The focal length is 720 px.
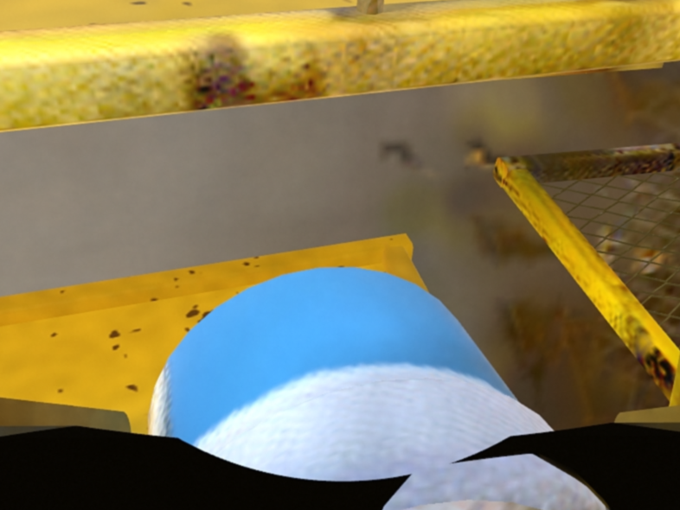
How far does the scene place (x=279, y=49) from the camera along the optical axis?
0.369 feet

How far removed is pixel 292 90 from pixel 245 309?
0.04 meters

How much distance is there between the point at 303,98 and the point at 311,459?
2.67 inches

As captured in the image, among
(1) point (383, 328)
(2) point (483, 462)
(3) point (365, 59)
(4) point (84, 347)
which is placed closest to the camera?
(2) point (483, 462)

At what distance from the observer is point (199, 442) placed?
0.09 meters

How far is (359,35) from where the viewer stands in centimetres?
11.6

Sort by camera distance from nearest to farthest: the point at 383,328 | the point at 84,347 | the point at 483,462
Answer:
the point at 483,462
the point at 383,328
the point at 84,347

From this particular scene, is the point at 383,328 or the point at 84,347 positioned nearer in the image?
the point at 383,328

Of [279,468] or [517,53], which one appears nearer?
[279,468]

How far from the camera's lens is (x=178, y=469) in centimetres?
1.7

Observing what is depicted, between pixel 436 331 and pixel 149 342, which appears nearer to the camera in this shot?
pixel 436 331

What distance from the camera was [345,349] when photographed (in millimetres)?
88

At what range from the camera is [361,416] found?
7.4 centimetres

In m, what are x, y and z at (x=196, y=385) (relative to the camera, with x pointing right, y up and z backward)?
(-0.019, -0.017, -0.095)

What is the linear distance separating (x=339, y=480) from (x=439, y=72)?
7.9cm

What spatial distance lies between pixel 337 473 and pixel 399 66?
7.5 cm

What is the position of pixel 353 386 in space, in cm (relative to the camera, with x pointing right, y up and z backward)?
(0.1, -1.5, -7.9)

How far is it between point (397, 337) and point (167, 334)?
21.1cm

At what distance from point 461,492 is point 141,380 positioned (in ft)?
0.71

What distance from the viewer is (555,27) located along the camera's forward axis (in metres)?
0.12

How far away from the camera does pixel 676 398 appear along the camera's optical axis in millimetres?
197

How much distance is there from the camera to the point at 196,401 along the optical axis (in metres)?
0.09

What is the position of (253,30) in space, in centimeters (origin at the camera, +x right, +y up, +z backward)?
(-1.3, 3.5, -11.3)
